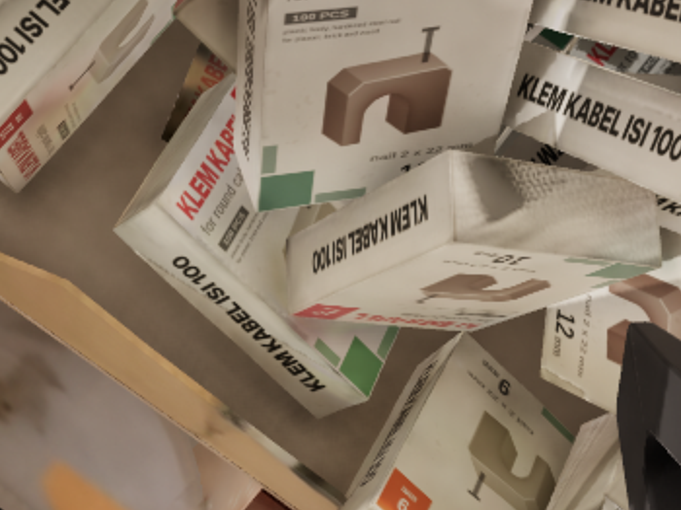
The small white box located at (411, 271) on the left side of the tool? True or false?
false

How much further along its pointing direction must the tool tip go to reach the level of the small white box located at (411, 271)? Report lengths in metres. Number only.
0.163

